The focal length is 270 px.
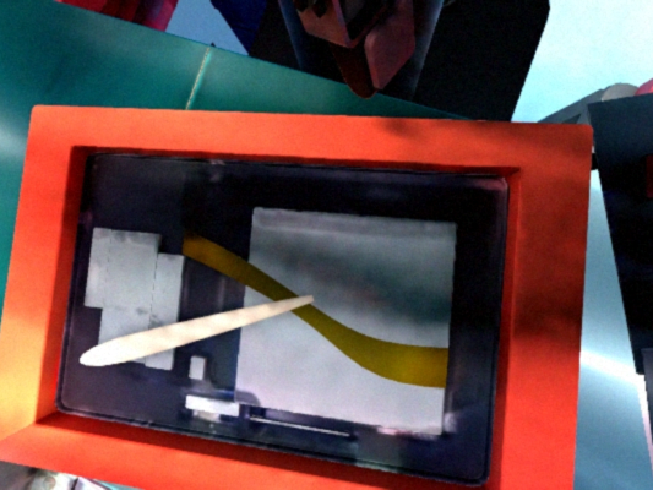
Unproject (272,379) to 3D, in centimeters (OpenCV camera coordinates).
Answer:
(-3.0, 7.7, 15.5)

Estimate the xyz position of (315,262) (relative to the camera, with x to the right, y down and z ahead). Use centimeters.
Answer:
(-0.6, 1.0, 15.4)

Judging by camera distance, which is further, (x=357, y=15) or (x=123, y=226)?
(x=123, y=226)

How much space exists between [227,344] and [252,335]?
0.066 ft

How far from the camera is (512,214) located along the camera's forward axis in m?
0.139

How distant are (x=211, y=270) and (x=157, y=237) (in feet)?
0.130

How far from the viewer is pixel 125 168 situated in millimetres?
180

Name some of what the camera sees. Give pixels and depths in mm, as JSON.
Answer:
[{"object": "tray", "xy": [529, 408], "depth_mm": 129}]

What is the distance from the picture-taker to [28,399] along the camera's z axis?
0.546 ft

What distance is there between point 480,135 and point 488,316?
3.82 inches

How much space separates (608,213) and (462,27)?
53.1 centimetres

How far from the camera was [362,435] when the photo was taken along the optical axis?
0.495 ft

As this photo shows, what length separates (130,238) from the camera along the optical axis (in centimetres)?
17.3

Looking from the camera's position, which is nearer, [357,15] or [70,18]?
[357,15]

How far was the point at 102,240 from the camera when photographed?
0.176 metres

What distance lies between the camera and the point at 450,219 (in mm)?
150

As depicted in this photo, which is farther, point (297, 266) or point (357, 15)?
point (297, 266)

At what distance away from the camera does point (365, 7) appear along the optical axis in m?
0.087
